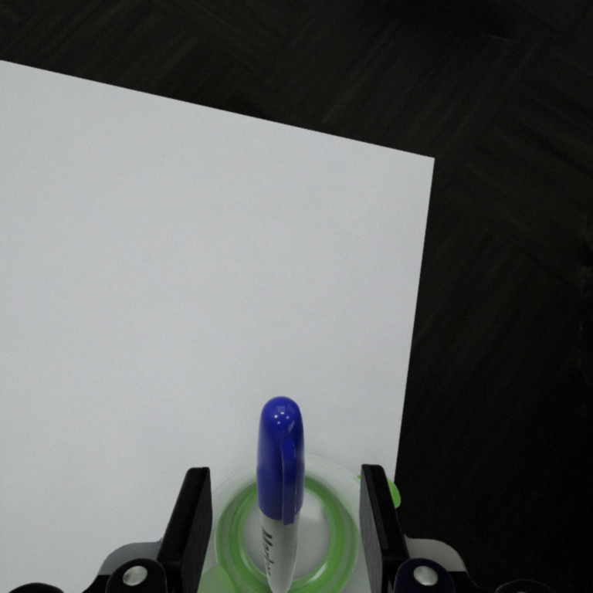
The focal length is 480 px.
* **the surface at (x=155, y=137) distance from fingertips:** 239 millimeters
* **fingertips to the surface at (x=196, y=457):** 125 millimeters
* **the surface at (x=38, y=412) left or right of hand:** Left
